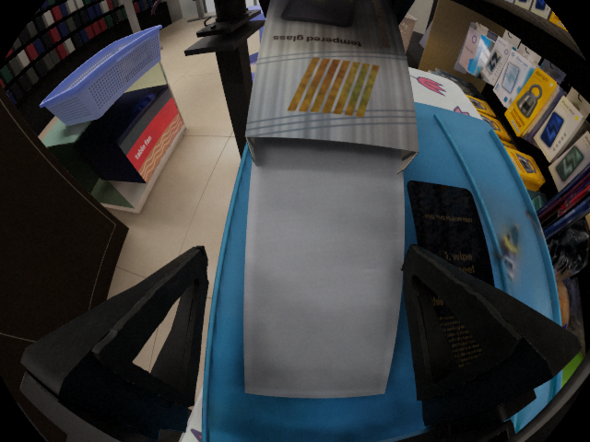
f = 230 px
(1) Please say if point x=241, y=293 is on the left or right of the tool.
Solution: left
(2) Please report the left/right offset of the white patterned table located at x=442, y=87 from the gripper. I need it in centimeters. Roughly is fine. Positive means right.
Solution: 22
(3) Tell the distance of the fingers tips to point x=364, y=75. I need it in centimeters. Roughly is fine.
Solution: 9
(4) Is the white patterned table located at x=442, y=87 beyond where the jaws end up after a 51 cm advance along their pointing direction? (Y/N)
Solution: N.
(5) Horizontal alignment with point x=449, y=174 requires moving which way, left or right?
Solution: right
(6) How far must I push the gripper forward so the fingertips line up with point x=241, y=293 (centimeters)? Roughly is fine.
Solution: 1
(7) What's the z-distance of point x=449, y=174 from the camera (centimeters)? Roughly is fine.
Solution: 17
